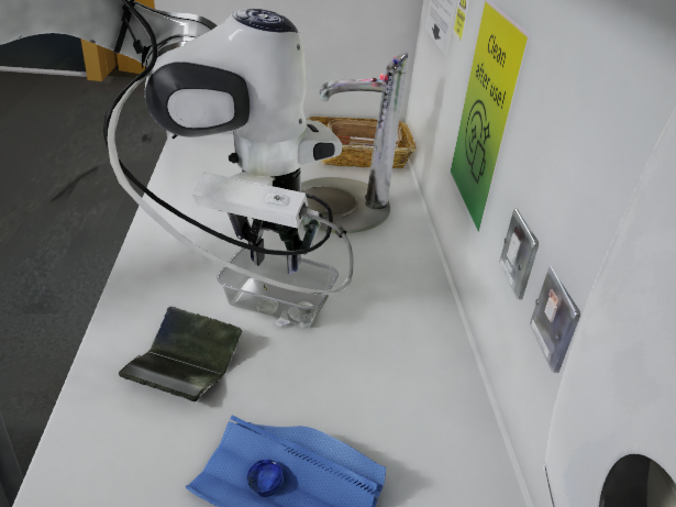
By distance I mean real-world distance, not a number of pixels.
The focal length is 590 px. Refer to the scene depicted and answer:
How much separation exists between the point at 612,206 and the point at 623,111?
0.083 metres

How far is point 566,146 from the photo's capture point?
62.4 cm

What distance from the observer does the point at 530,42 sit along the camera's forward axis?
2.382 ft

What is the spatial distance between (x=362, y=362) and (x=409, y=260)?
0.281 m

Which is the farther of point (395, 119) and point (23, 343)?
point (23, 343)

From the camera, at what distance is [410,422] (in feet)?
2.528

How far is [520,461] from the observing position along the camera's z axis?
28.31 inches

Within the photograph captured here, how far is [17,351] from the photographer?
6.650 ft

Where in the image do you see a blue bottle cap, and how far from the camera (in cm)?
(270, 477), 66.8 cm

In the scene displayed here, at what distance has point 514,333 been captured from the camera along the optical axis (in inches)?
29.42

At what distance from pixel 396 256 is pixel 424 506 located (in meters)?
0.494

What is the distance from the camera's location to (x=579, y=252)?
590 mm

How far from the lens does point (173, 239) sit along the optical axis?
107.1cm

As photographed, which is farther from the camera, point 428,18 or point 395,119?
point 428,18

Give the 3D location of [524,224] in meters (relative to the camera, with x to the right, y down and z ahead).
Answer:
(0.227, -0.035, 0.718)

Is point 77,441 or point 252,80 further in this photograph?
point 77,441

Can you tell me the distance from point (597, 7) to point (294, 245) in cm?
45.2

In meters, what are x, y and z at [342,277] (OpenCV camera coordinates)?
(0.008, 0.041, 1.016)
